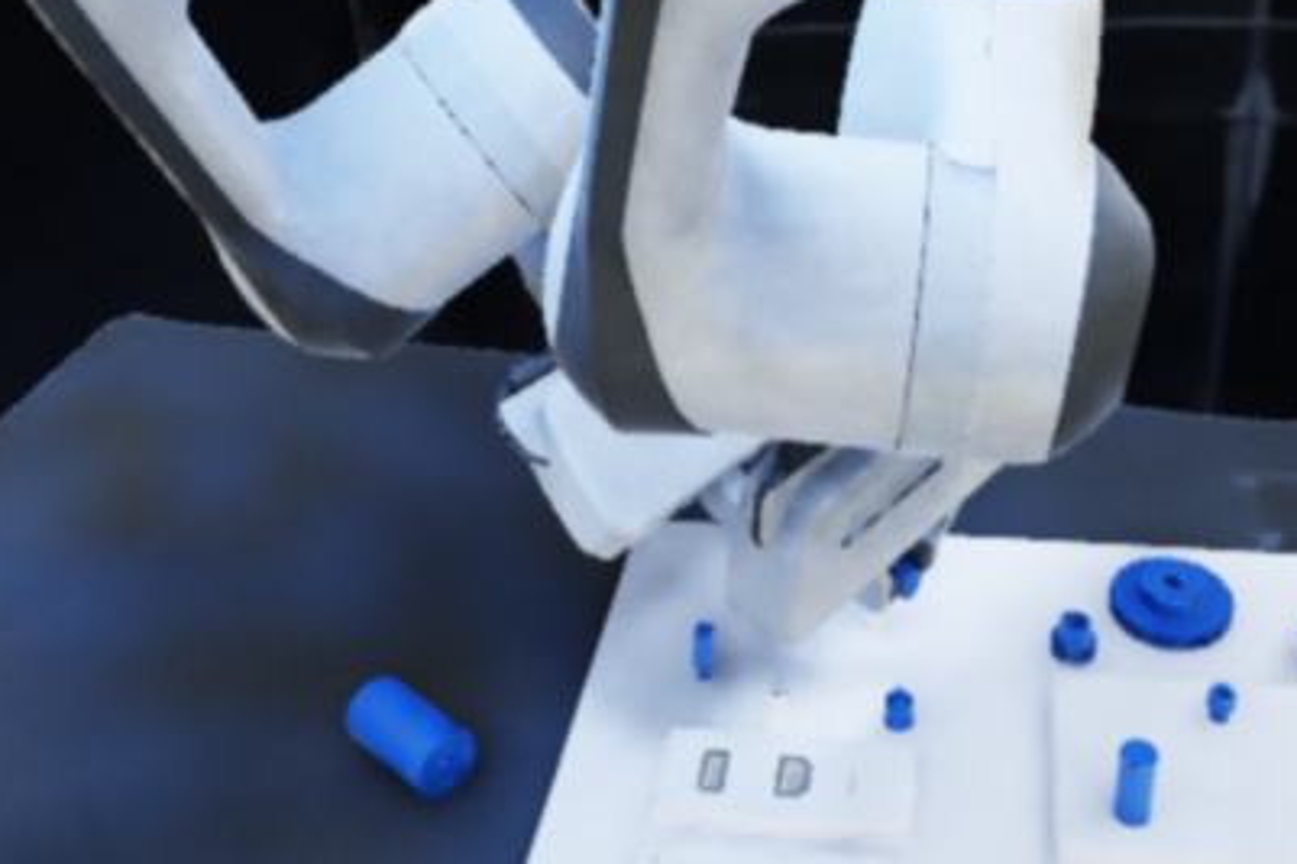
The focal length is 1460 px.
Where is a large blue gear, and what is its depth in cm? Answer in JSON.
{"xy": [1175, 603], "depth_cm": 73.6}
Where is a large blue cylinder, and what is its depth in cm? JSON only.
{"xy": [380, 713], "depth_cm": 69.2}
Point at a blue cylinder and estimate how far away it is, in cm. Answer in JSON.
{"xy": [1140, 768], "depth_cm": 61.2}
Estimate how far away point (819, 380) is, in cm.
41.8
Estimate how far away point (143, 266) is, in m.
1.389
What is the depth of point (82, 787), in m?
0.703
